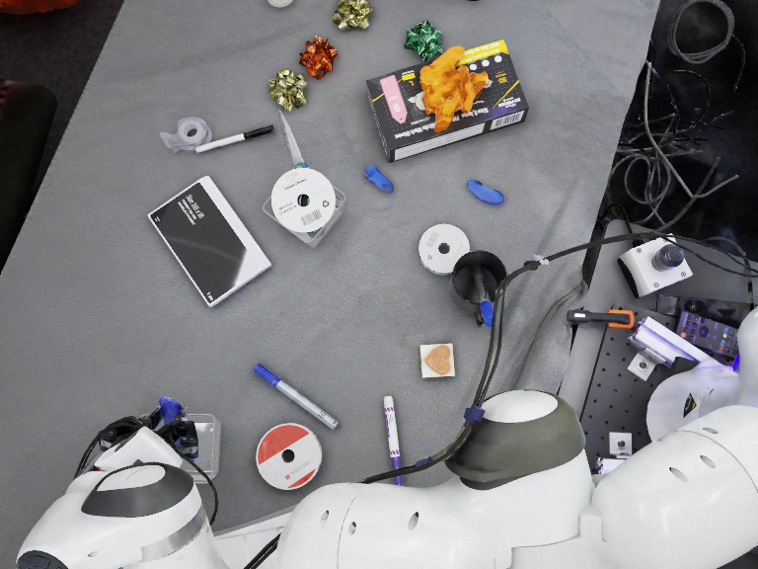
- sensor-to-orange glove located at column 441, row 83 distance (centimeters): 110
- the ribbon spool located at column 324, row 192 width (centimeters): 10
- 3D dist the orange glove located at column 441, row 83 to the green gift bow located at column 416, row 41 (centimeters): 16
